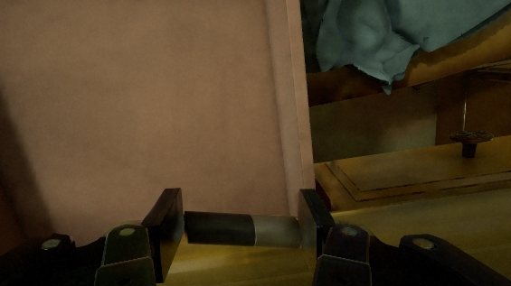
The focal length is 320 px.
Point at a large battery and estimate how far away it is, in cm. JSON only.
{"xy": [194, 229], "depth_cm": 12.9}
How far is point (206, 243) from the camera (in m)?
0.132
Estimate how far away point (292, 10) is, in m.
0.201
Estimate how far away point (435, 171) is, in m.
0.260
